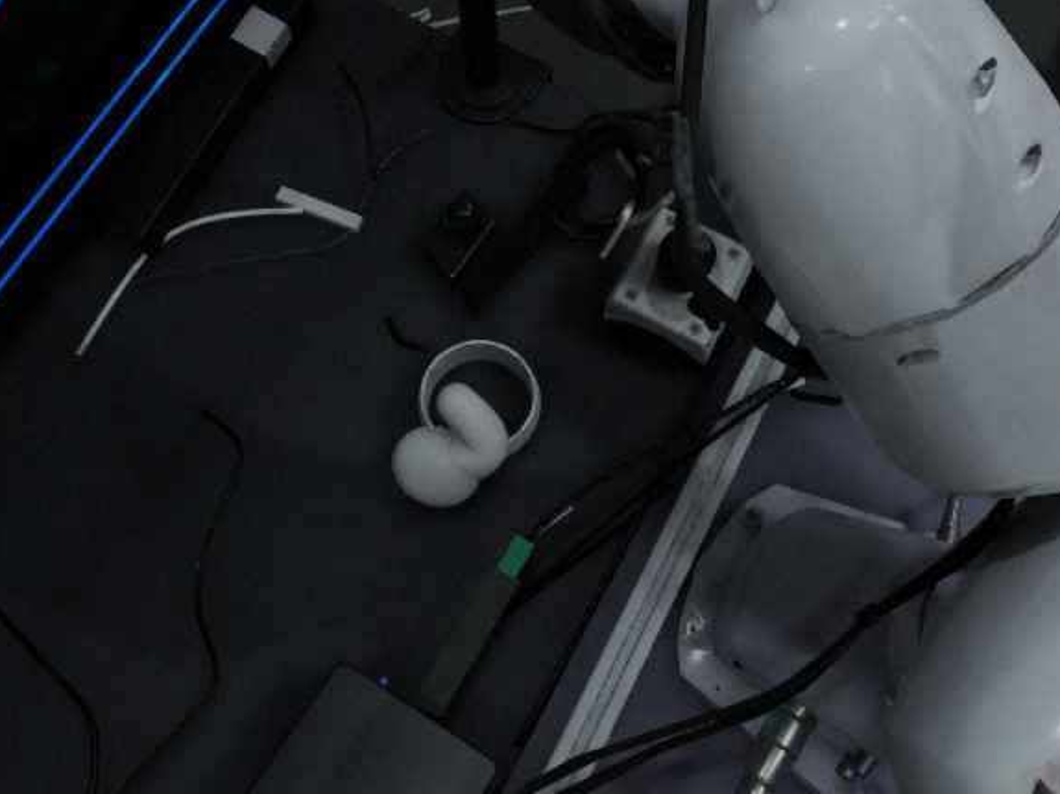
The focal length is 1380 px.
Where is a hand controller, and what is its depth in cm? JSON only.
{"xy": [460, 460], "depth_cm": 87.3}
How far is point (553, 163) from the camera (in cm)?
100.6
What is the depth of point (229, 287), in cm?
95.5
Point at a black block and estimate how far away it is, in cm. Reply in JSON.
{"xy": [464, 237], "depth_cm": 95.0}
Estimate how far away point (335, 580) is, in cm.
87.8
